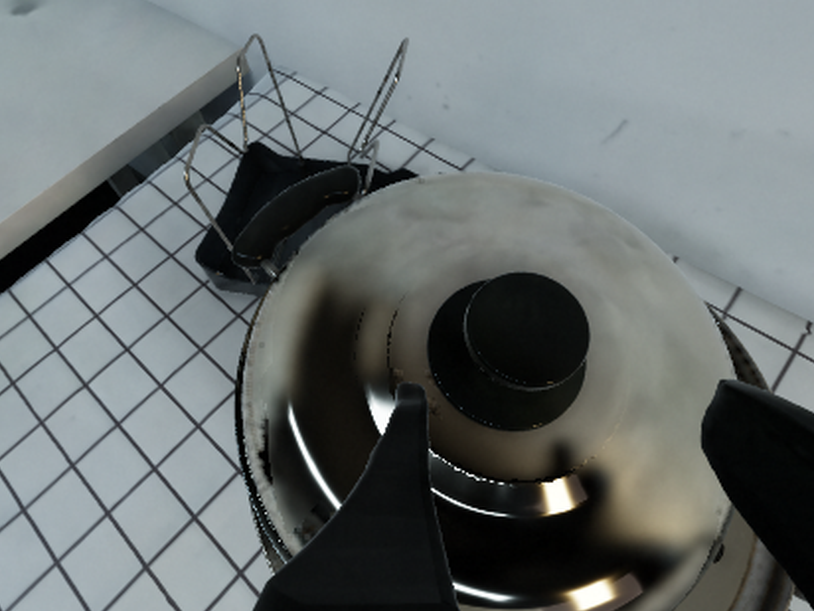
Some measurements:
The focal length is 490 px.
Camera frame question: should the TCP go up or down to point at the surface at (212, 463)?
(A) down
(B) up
(A) down

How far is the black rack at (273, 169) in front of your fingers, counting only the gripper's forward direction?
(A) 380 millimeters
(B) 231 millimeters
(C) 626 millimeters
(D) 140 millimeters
(A) 380 millimeters

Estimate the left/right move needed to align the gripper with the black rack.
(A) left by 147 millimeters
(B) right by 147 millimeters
(A) left by 147 millimeters

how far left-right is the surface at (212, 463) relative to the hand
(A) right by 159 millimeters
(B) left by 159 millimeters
(B) left by 159 millimeters

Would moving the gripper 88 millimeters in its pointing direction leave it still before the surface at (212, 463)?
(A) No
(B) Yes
(B) Yes

